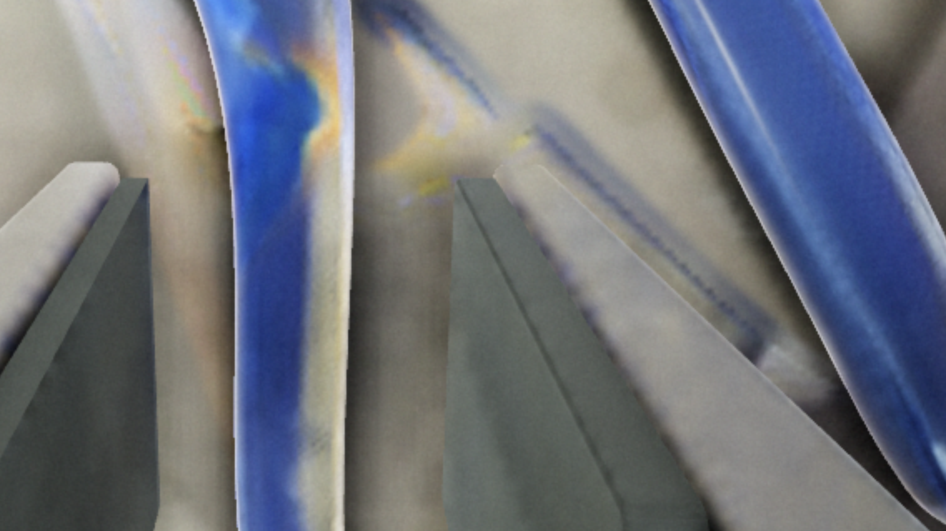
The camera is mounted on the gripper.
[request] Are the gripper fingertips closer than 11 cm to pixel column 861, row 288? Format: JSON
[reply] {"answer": true}
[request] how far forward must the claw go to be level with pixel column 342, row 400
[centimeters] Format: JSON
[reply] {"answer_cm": 1.0}
